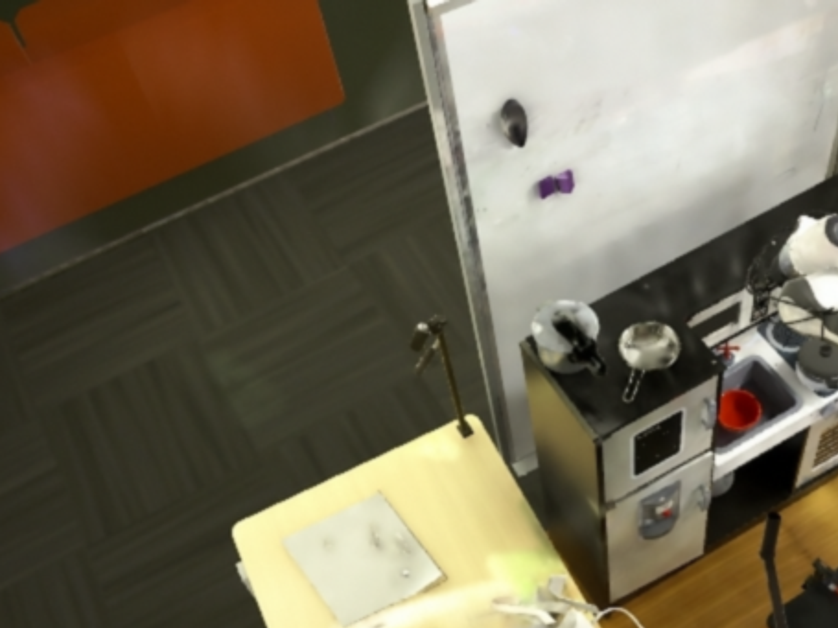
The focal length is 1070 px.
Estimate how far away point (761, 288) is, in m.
2.104
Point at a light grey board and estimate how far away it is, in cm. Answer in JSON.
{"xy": [361, 571], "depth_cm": 253.0}
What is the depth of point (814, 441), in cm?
267.1
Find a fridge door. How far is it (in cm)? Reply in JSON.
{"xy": [649, 547], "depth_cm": 257.1}
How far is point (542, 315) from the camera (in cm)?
213.2
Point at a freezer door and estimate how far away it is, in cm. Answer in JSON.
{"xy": [643, 441], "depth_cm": 216.7}
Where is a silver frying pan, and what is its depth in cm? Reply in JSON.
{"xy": [654, 345], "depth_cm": 217.3}
